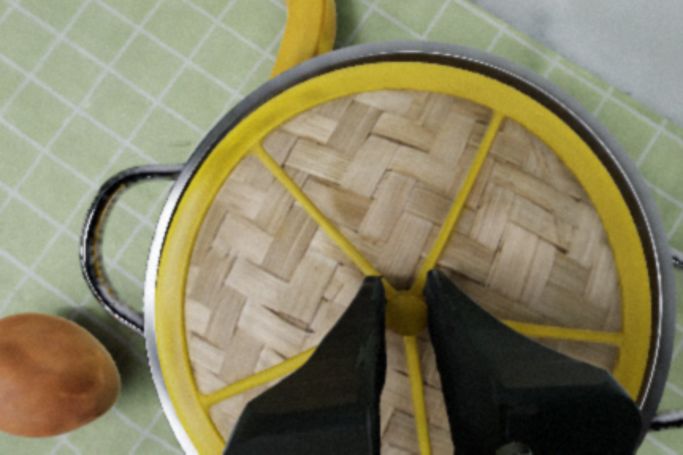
remaining gripper advance to the orange brown potato located at (35, 374) in meters? 0.04
Figure out if the end effector must move up or down in its own image frame to point at the orange brown potato located at (35, 374). down
Left or right: where is the orange brown potato located at (35, 374) relative to the jaws? left
